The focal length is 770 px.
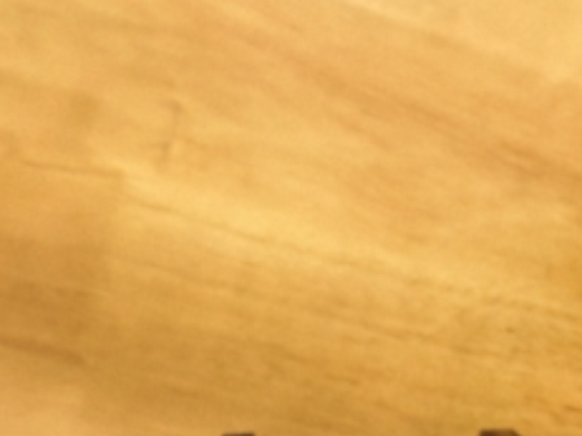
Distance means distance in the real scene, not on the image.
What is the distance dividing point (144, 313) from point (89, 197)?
4.7cm

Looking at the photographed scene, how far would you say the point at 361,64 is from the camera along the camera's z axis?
0.263 m

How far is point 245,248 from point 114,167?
2.15 inches

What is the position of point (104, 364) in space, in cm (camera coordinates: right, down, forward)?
(-7.0, 5.4, 27.8)

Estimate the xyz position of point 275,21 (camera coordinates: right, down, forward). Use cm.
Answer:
(-0.6, -6.5, 25.5)

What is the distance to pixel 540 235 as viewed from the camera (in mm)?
293

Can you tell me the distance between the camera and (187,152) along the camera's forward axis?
0.858 ft

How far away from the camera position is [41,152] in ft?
0.830

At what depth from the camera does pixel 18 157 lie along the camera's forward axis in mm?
252

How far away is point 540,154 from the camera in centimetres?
28.4

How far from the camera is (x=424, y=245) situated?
28.6 cm

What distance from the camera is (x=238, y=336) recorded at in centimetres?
28.4

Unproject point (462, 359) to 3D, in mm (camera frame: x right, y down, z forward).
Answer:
(65, 54, 302)

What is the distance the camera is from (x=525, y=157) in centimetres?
28.3
